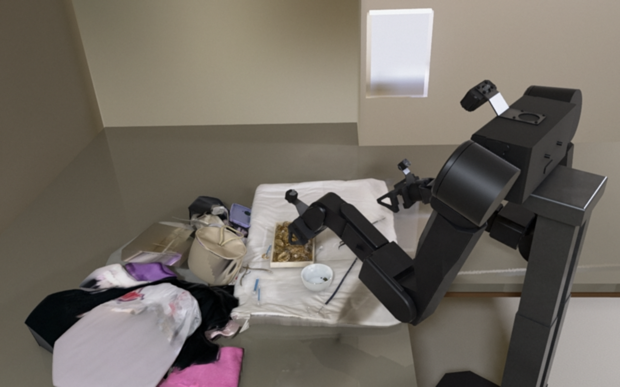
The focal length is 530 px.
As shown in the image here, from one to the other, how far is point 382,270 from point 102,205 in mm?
1179

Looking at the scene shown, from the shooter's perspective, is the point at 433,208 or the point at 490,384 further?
the point at 490,384

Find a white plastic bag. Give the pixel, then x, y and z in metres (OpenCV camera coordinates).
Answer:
(136,357), at (-0.389, 0.368, 1.190)

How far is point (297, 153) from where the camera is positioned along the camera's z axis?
2.230m

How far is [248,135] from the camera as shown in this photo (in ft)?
7.925

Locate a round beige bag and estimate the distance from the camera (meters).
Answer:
(224, 261), 1.391 meters

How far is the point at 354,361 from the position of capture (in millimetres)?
1251

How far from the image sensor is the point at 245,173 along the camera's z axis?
6.859 ft

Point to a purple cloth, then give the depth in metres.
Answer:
[141, 268], 1.393 metres

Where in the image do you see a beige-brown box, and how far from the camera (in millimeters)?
(162,243), 1467 millimeters

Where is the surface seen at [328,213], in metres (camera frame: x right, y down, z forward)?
(0.045, 0.049, 1.315)

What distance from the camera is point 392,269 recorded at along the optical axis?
3.903 ft

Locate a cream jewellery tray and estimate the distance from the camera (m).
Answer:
(291,265), 1.511 m

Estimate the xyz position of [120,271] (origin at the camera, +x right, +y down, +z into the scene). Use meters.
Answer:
(-0.499, 0.205, 1.397)

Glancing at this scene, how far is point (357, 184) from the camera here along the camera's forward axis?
1905 mm

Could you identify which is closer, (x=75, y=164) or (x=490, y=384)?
(x=490, y=384)

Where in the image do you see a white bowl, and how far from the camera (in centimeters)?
(320, 271), 147.1 centimeters

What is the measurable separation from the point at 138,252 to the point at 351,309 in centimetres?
58.0

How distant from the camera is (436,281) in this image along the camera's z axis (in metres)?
1.068

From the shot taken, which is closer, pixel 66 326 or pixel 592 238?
pixel 66 326

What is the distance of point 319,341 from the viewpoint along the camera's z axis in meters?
1.309

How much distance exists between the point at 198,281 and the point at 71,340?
1.201ft

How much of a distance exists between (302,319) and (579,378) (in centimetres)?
139.9
